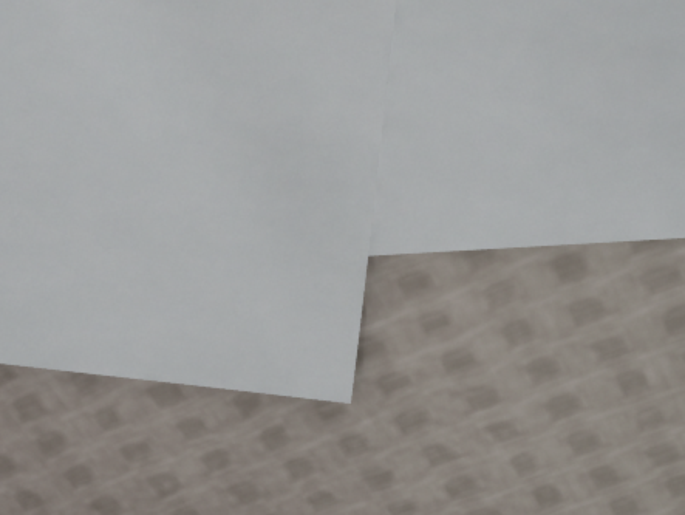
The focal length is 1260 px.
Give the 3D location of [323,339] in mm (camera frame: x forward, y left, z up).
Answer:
(195, 3, -13)

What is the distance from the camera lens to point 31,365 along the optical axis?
0.666ft

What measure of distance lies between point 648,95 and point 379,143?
0.038 metres

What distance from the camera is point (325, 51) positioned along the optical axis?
0.555 ft

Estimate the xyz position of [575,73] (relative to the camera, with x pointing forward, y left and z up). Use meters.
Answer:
(0.168, -0.032, 0.025)

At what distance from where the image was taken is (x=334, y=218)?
18.3 centimetres

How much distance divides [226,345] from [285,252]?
0.066ft

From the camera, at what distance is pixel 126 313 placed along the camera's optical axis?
196 mm

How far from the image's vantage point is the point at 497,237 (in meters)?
0.183

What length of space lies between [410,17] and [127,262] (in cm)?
5.8

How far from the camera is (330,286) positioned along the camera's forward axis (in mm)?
190

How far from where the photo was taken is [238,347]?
198 millimetres

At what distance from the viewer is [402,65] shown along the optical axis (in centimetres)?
17.0

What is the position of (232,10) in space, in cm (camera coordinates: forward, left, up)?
(16.7, 1.4, 3.3)

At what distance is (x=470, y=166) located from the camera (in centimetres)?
17.7
